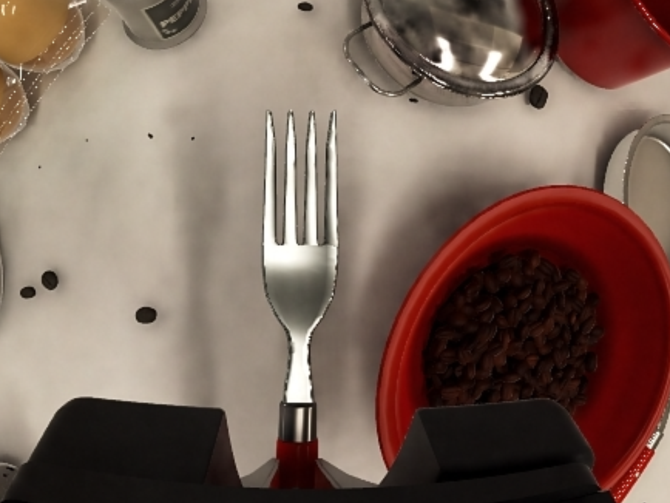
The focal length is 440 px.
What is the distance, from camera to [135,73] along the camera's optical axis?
0.648ft

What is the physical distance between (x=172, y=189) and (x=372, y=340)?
12.4 centimetres

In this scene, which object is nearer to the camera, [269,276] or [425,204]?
[269,276]

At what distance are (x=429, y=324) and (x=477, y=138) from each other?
3.84 inches

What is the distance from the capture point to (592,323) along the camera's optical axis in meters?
0.206

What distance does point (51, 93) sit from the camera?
193mm

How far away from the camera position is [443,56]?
17.1 cm

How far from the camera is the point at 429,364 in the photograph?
0.673 feet

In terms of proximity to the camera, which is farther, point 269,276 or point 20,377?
point 20,377

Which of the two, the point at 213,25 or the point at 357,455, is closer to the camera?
the point at 213,25

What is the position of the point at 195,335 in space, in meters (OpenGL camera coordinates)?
(-0.068, -0.042, -0.208)

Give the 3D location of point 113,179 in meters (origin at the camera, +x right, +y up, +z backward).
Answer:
(-0.110, 0.037, -0.200)

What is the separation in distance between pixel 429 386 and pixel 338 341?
51 millimetres

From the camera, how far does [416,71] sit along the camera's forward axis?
0.172 metres

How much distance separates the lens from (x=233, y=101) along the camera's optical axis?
0.668 ft

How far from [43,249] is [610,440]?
0.318 metres

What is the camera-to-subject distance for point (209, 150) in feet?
0.669
